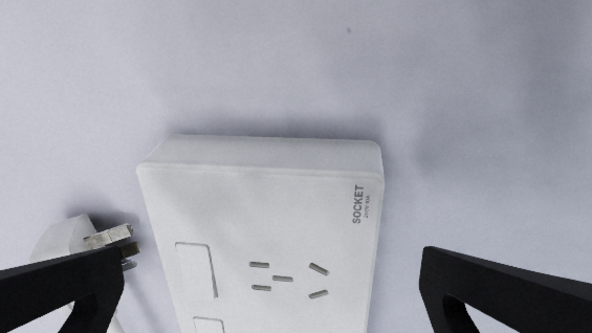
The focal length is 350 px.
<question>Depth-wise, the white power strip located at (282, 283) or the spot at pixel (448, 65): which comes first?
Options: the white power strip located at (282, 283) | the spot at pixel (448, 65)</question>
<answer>the spot at pixel (448, 65)</answer>
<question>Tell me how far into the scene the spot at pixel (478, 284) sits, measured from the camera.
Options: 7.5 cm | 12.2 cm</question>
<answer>7.5 cm</answer>
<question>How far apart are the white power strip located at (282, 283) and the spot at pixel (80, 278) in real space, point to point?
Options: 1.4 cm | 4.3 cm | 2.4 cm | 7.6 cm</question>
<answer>7.6 cm</answer>
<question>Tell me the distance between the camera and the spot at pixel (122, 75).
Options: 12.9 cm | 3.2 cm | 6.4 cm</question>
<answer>12.9 cm</answer>
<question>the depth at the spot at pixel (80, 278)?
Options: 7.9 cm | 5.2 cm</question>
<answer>7.9 cm</answer>
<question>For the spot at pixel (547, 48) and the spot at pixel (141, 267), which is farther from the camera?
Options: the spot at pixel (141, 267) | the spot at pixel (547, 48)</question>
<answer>the spot at pixel (141, 267)</answer>
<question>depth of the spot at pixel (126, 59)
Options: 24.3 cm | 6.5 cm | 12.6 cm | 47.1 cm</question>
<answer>12.6 cm</answer>
